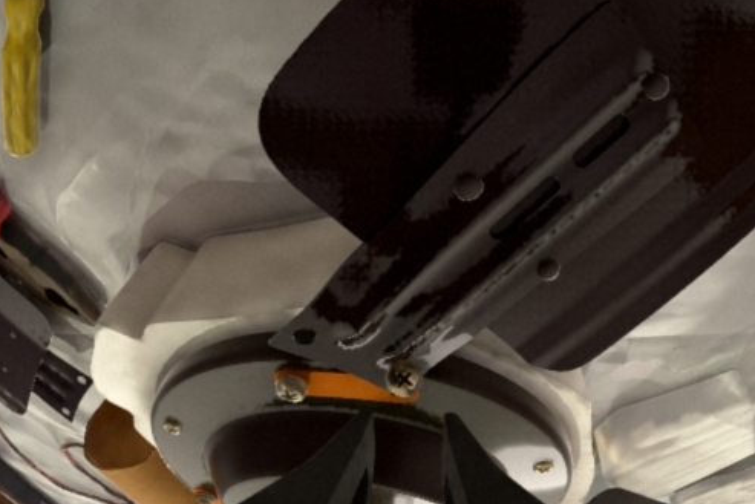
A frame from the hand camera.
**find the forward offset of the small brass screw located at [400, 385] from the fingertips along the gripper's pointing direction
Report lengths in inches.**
about 0.4 in

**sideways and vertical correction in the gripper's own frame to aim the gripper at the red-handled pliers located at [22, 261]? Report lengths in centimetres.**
left: 20.4 cm and up: 2.1 cm

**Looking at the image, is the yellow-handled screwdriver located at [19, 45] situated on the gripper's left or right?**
left

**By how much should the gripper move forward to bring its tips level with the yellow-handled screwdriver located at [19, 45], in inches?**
about 1.9 in

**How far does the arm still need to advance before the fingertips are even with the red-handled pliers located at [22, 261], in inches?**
about 3.1 in

